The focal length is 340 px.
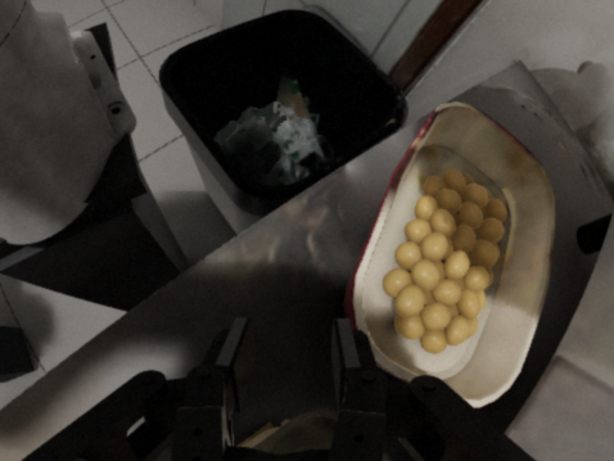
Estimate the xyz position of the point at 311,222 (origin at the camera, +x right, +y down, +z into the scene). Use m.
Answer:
(0.004, -0.006, 0.273)

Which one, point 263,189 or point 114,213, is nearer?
point 114,213

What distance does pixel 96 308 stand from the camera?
85.5 centimetres

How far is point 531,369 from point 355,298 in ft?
0.79

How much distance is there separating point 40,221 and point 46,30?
5.09 inches

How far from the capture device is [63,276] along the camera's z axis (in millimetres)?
285

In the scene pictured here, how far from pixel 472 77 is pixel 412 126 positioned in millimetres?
377

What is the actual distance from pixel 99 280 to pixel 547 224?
48.5 cm

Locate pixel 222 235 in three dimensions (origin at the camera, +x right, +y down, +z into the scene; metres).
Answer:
(-0.255, 0.015, 1.009)

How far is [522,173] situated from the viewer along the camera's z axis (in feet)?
0.97

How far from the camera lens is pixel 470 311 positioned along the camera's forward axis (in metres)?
0.24

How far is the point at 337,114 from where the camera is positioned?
865 millimetres

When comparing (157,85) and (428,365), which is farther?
(157,85)

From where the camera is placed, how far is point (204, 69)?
687mm

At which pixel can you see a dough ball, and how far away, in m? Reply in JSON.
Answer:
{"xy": [455, 271], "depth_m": 0.251}

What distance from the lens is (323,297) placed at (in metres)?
0.26

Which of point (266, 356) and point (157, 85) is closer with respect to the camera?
point (266, 356)

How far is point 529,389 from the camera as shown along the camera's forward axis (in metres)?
0.27
